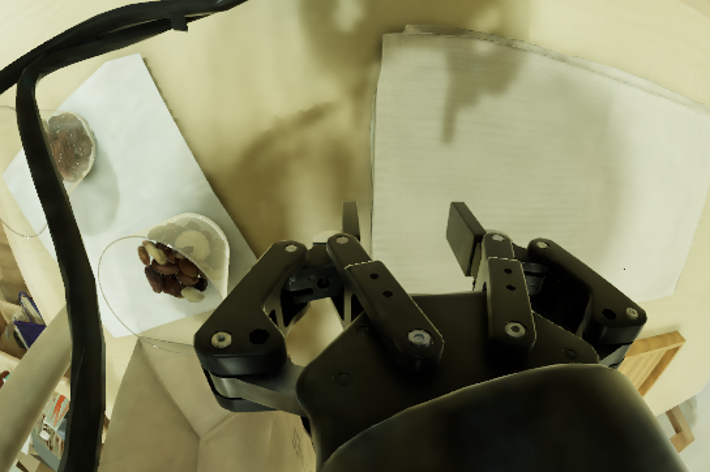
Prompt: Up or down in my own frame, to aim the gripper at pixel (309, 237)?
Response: down

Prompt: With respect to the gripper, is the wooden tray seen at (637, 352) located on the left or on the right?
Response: right

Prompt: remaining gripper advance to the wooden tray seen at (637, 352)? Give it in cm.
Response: about 3.0 cm

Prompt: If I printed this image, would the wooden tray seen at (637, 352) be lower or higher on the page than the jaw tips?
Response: lower

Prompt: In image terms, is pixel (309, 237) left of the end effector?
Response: yes

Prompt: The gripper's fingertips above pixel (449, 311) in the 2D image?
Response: yes

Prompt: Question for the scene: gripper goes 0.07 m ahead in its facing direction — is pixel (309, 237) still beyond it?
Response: no

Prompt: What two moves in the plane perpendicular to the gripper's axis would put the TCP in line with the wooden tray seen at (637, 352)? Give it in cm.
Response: 32.7 cm right and 21.5 cm down

